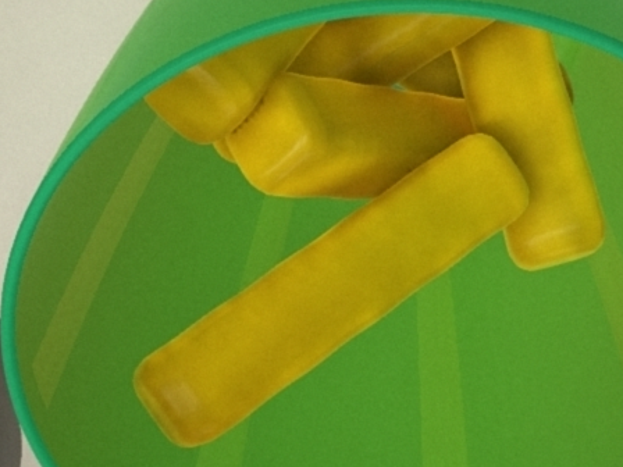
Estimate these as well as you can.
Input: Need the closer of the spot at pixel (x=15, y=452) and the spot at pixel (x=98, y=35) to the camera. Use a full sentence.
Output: From the camera's viewpoint, the closer of the spot at pixel (x=15, y=452) and the spot at pixel (x=98, y=35) is the spot at pixel (x=15, y=452).
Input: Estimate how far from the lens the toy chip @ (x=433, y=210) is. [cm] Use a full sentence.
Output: The toy chip @ (x=433, y=210) appears at a camera distance of 18.0 centimeters.
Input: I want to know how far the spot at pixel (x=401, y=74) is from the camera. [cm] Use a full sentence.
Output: The camera's distance to the spot at pixel (x=401, y=74) comes out to 19.5 centimeters.
